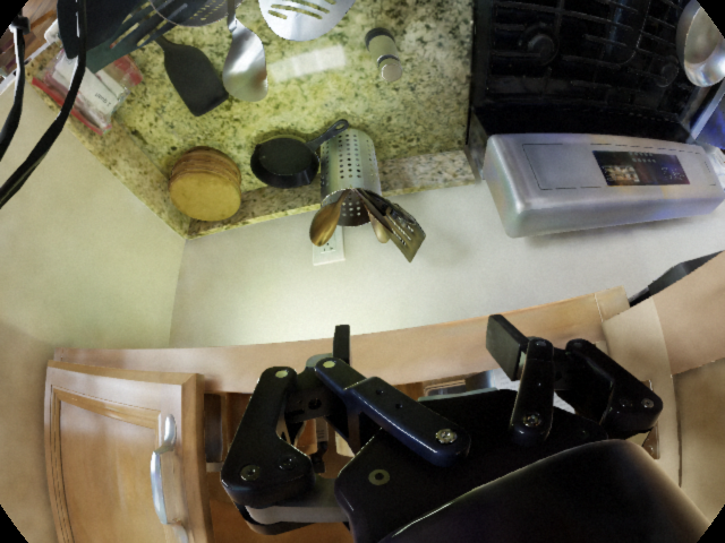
Prompt: Farther one, the point at 195,9 or the stove grate at 637,91?
Response: the stove grate at 637,91

Prompt: Farther one, the steel serving spoon at 248,66 or the black spatula at 202,94?
Response: the black spatula

Prompt: Farther one, the point at 266,13 or the metal utensil holder at 364,144?
Response: the metal utensil holder at 364,144

Prompt: Farther one, the point at 254,191 or the point at 518,365?
Response: the point at 254,191

